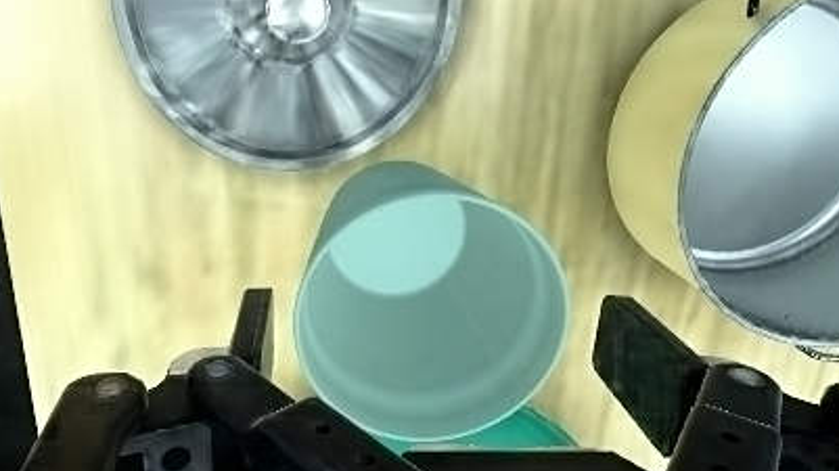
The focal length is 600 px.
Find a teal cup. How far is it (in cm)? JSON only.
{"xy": [388, 342], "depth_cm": 21.6}
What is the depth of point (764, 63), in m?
0.22
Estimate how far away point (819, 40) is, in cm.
21.9
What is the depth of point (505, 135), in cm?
22.8
